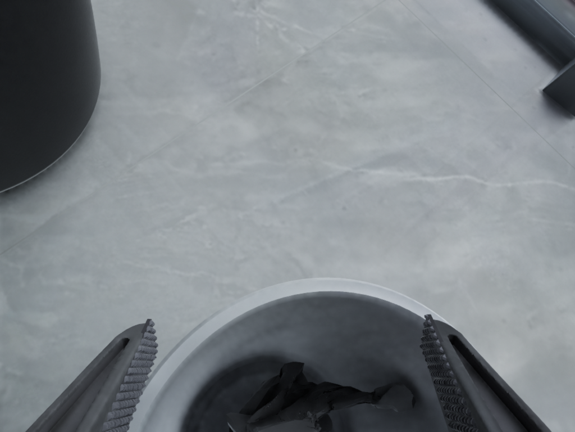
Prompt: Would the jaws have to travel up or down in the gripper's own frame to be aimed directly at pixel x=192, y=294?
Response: Down.

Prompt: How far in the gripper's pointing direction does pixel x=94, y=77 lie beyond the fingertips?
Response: 38.6 centimeters.

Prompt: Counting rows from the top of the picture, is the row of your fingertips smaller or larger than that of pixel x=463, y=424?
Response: Smaller.

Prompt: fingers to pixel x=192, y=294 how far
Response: 36.3 centimeters.

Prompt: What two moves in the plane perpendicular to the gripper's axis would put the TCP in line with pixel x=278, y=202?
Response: 1.0 centimeters to the left / 12.3 centimeters down.

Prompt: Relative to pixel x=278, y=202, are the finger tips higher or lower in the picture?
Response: Lower.

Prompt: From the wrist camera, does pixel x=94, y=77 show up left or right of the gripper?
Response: Left.

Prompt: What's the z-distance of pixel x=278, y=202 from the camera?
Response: 53.7 centimeters.

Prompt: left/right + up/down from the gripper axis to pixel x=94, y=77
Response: 20.2 centimeters to the left / 2.1 centimeters up.

